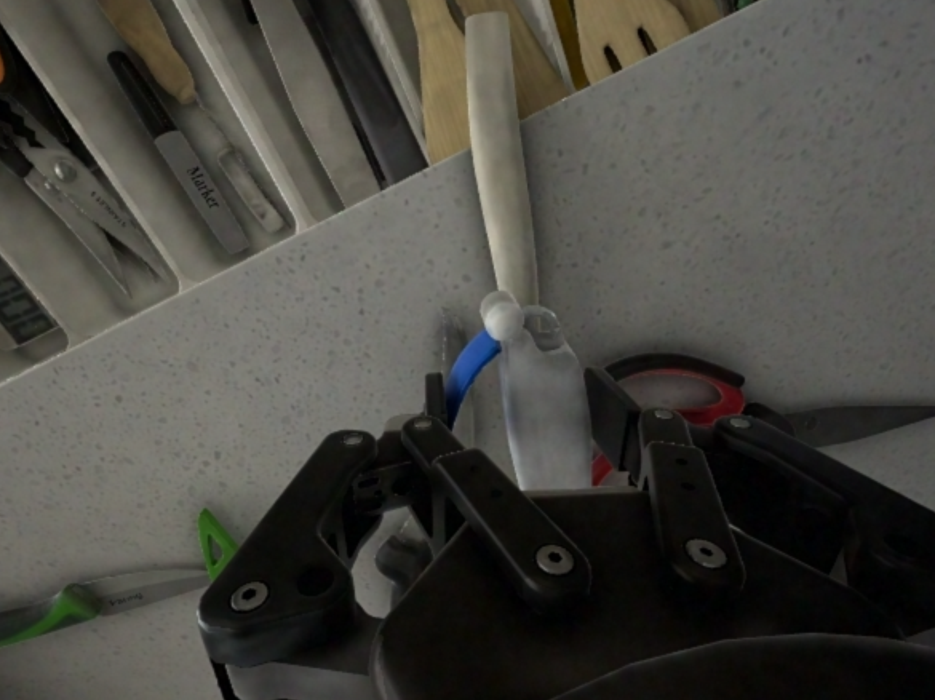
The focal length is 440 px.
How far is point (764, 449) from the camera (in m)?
0.110
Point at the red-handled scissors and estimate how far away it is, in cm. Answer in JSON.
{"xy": [812, 429], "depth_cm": 23.9}
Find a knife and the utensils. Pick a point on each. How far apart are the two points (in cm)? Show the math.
Knife: pixel (56, 612), depth ~ 24.5 cm
Utensils: pixel (314, 79), depth ~ 27.5 cm
Difference in the image plane ~ 34.3 cm
Depth difference = 27.5 - 24.5 = 3.0 cm
Straight-line distance = sqrt(difference in the image plane**2 + depth difference**2) = sqrt(34.3**2 + 3.0**2) = 34.4 cm
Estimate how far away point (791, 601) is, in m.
0.071
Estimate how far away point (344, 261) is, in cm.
19.8
